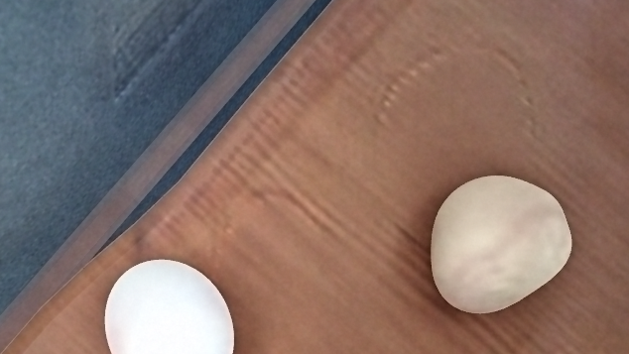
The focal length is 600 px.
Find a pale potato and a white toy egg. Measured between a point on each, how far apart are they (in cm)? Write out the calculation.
Pale potato: pixel (529, 234), depth ≈ 20.1 cm
White toy egg: pixel (181, 324), depth ≈ 19.4 cm
Gap in the image plane ≈ 11.9 cm
Depth gap = 20.1 - 19.4 = 0.7 cm
Straight-line distance = sqrt(gap in the image plane^2 + depth gap^2) = sqrt(11.9^2 + 0.7^2) = 11.9 cm
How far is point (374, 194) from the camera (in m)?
0.237
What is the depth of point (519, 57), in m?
0.240
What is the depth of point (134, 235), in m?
0.239
